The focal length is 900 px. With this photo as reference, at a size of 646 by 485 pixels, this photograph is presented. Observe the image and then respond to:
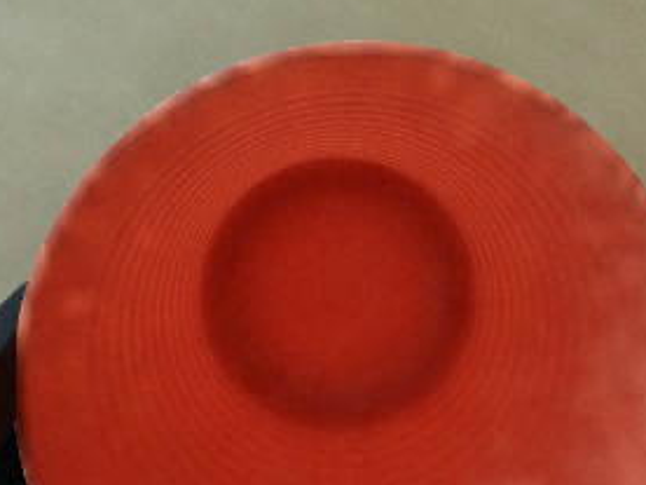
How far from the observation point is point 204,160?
125mm

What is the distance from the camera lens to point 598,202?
0.353 ft

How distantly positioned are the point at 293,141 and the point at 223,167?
0.047 feet

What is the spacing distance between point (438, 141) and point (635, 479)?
0.177 ft

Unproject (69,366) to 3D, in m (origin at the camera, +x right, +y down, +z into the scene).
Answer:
(-0.031, 0.015, 0.110)

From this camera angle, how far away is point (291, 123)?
128 millimetres

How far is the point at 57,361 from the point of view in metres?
0.107

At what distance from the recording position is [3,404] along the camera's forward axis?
95mm

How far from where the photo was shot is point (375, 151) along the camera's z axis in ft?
0.520

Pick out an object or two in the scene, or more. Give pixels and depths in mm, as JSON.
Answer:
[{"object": "red-orange plastic cup", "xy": [415, 359], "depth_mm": 183}]

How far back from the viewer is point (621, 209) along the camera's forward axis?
103 mm

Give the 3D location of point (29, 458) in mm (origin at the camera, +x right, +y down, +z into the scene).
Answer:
(-33, 24, 99)

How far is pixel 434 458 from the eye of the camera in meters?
0.154
